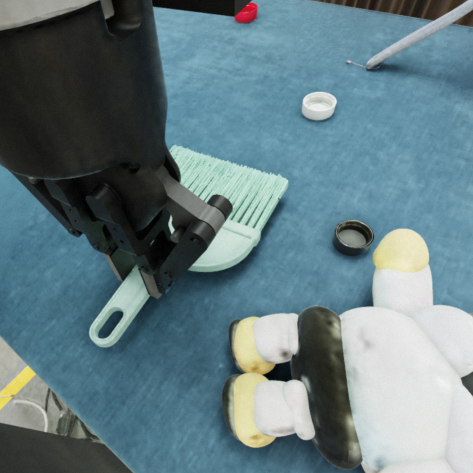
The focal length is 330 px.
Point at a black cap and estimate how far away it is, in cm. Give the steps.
Location: (361, 235)
Edges: (347, 255), (358, 220)
Span in the image = √((358 − 347)² + (255 − 220)²) = 37 px
Actual span ≈ 2.9 cm
Distance from the camera = focal length × actual span / span in the image = 330 × 2.9 / 37 = 25.9 cm
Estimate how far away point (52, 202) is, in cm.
19.3
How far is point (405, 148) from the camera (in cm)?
30.1
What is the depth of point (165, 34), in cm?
46.9
